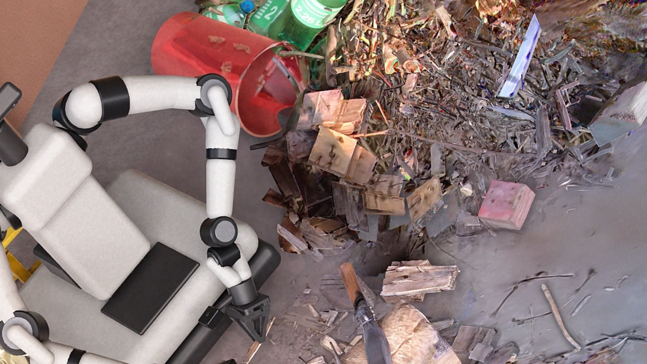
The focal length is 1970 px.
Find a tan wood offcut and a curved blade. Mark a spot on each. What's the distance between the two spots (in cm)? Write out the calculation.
Tan wood offcut: pixel (326, 154), depth ≈ 424.9 cm
Curved blade: pixel (378, 339), depth ≈ 391.6 cm
Gap across the image ≈ 38.7 cm
Depth gap = 424.9 − 391.6 = 33.3 cm
Total distance = √(gap across the image² + depth gap²) = √(38.7² + 33.3²) = 51.1 cm
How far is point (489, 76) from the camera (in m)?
4.306
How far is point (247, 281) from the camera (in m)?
4.105
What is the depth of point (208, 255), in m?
4.125
